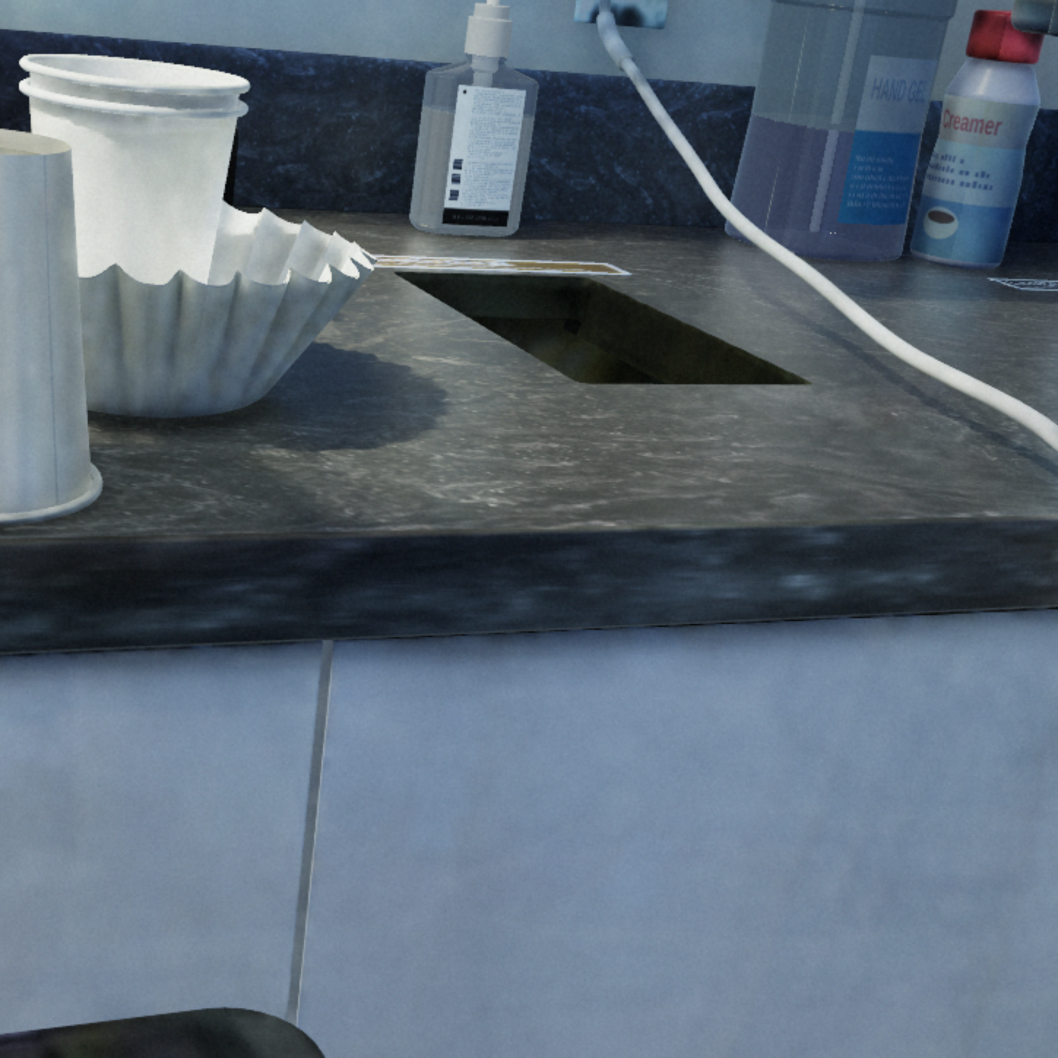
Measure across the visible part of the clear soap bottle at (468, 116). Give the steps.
Real size ≈ 7.3 cm
Edge pixels: (422, 111), (533, 125)
Apparent size = sqrt((533 - 422)^2 + (125 - 111)^2) = 112 px
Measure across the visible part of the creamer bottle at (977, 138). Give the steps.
Real size ≈ 5.8 cm
Edge pixels: (939, 129), (1025, 149)
Apparent size = sqrt((1025 - 939)^2 + (149 - 129)^2) = 88 px
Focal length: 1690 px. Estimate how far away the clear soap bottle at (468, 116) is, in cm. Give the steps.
Depth = focal length * real size / apparent size = 1690 * 7.3 / 112 = 110.2 cm
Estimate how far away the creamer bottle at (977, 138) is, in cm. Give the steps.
Depth = focal length * real size / apparent size = 1690 * 5.8 / 88 = 111.4 cm
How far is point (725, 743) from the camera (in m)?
0.64
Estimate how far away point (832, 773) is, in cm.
65.8
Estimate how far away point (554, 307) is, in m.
1.01
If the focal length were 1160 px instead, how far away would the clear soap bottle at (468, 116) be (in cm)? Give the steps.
Depth = focal length * real size / apparent size = 1160 * 7.3 / 112 = 75.6 cm
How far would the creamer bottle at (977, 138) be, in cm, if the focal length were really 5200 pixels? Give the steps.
Depth = focal length * real size / apparent size = 5200 * 5.8 / 88 = 342.7 cm
